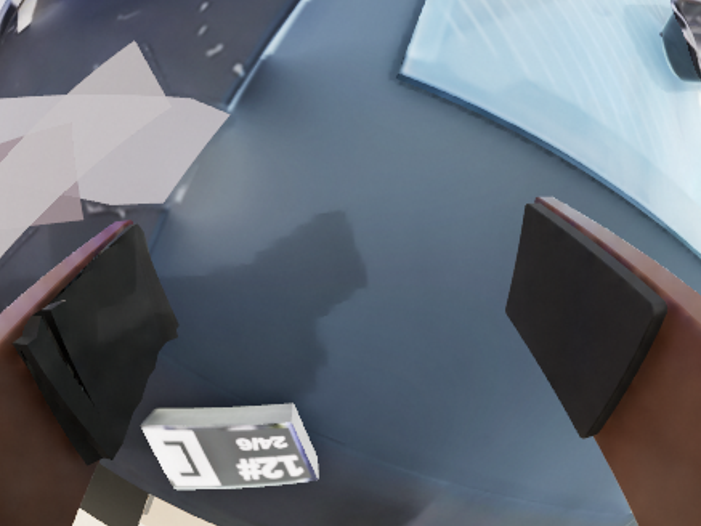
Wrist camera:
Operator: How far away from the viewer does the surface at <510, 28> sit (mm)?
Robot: 109 mm
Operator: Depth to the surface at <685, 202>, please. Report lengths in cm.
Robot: 12 cm
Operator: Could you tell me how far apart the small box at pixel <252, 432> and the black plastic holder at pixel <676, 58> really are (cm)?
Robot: 26 cm
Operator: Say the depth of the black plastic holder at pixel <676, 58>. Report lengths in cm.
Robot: 10 cm
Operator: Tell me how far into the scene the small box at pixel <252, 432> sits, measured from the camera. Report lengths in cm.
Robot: 11 cm
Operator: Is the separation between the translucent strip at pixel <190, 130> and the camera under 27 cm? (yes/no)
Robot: yes
